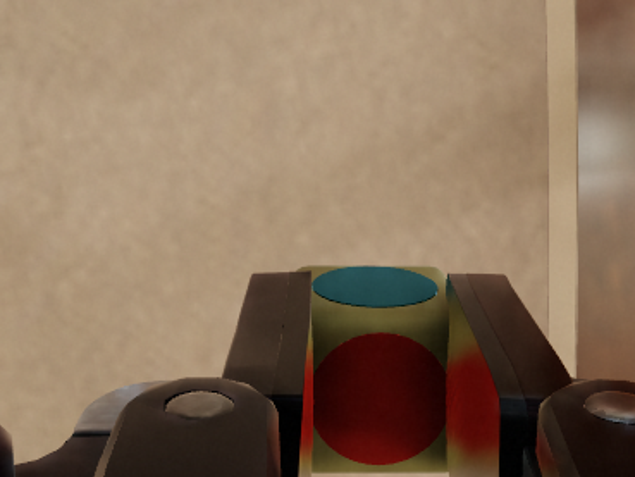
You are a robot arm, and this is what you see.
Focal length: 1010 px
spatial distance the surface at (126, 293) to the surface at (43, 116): 4.8 cm
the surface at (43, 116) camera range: 24.4 cm
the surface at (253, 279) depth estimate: 11.4 cm
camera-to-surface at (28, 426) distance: 26.4 cm
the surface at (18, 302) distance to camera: 25.6 cm
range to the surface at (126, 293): 25.4 cm
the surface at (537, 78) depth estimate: 23.6 cm
